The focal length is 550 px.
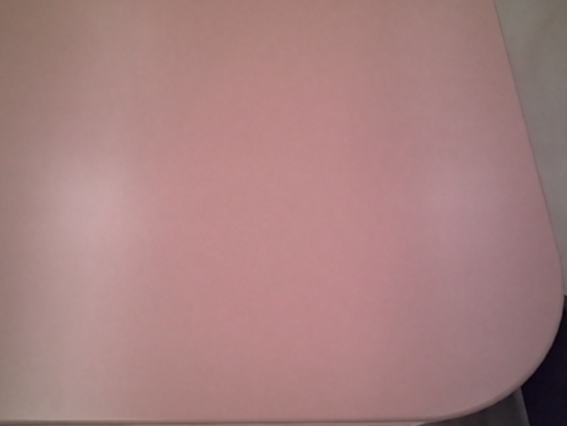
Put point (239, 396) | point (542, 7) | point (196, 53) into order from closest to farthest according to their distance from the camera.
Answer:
point (239, 396), point (196, 53), point (542, 7)

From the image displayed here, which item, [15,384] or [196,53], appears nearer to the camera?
[15,384]

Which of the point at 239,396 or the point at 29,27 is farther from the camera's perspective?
the point at 29,27

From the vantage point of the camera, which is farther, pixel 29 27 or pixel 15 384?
pixel 29 27

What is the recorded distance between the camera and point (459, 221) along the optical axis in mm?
71

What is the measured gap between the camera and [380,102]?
80mm

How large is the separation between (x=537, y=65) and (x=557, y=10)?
2.0 centimetres

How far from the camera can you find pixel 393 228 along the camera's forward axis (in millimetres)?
71

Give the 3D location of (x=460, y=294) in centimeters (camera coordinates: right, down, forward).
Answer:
(2.1, 1.0, 6.6)

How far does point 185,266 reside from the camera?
68 millimetres

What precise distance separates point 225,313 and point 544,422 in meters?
0.050

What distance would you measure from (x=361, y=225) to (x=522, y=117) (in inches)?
1.17

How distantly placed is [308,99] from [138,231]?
3.1 cm

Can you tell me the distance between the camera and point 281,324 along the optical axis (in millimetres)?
65

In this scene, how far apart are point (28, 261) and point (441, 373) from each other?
51mm

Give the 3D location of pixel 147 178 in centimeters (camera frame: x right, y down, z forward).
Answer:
(-1.8, -0.5, 7.4)

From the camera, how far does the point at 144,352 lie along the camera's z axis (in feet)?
0.208

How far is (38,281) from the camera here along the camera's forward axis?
6.7 centimetres

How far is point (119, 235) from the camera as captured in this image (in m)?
0.070

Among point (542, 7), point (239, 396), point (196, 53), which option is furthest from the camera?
point (542, 7)

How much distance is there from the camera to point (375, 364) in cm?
6.3

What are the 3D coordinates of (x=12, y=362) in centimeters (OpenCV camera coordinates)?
(-3.1, 1.7, 6.3)
